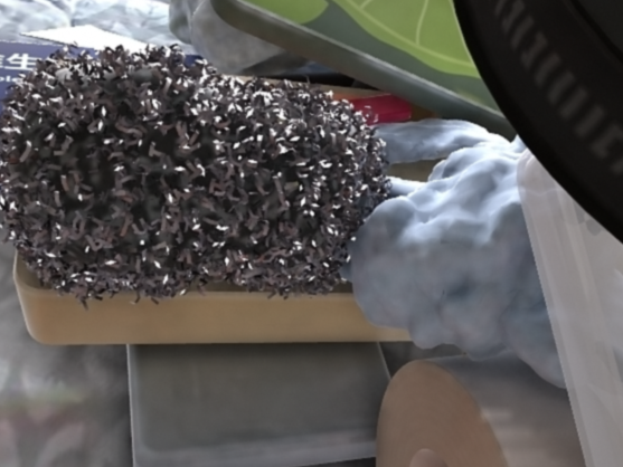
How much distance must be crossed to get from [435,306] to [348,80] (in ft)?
0.434

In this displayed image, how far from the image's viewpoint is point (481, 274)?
0.113 m

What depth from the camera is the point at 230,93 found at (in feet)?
0.354

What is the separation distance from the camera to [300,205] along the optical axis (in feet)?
0.364

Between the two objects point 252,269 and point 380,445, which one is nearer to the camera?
point 252,269

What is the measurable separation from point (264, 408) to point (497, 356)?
0.052 meters

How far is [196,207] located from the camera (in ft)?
0.347

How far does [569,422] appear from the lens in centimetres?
10.9

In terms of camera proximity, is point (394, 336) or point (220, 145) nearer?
point (220, 145)

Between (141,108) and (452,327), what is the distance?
6.2 cm

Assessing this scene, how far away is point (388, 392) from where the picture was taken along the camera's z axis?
142 millimetres

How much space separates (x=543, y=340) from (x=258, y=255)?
0.157ft

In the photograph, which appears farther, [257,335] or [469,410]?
[257,335]

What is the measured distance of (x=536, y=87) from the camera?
0.063m

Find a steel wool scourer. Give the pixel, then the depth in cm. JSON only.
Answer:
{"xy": [185, 168], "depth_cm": 10.4}

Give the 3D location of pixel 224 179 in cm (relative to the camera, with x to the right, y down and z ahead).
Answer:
(-1.3, -0.8, 10.5)

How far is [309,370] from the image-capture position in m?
0.157

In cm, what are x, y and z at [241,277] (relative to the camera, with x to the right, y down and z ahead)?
(-1.2, 0.8, 11.6)
